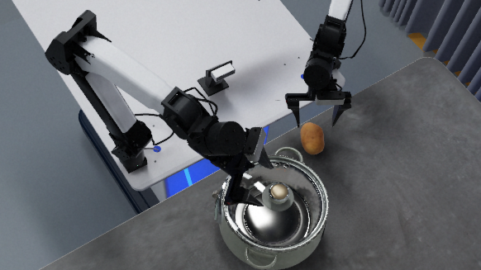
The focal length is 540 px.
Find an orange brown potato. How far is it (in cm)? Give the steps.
Position in the image: (307, 130)
Edges: (311, 123), (311, 154)
Size in the image = 154 - 123 = 31 px
True size ≈ 8.4 cm
Distance from the camera = focal length × true size / size in the image = 540 × 8.4 / 31 = 146.3 cm
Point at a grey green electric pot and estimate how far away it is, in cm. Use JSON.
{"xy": [252, 253], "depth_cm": 116.4}
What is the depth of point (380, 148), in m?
1.471
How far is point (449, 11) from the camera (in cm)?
242.1
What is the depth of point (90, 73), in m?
1.043
